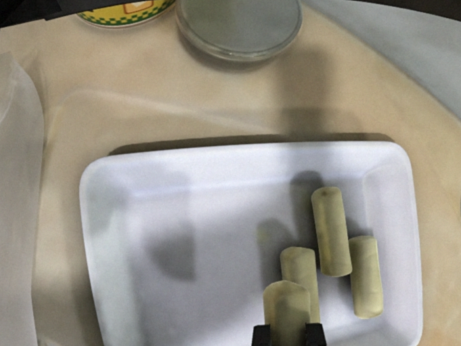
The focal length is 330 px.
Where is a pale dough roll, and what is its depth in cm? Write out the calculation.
Pixel: (366, 258)
Endpoints: (360, 235), (370, 318)
Size in pixels = sqrt((370 - 360)**2 + (318 - 235)**2) = 84 px
True size ~ 6.6 cm
Distance = focal length * true size / size in pixels = 330 * 6.6 / 84 = 25.9 cm
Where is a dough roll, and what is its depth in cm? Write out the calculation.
Pixel: (334, 246)
Endpoints: (325, 186), (337, 276)
Size in pixels = sqrt((337 - 325)**2 + (276 - 186)**2) = 91 px
True size ~ 6.5 cm
Distance = focal length * true size / size in pixels = 330 * 6.5 / 91 = 23.6 cm
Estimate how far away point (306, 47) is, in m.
0.26
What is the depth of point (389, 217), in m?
0.27
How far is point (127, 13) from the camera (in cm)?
19.4
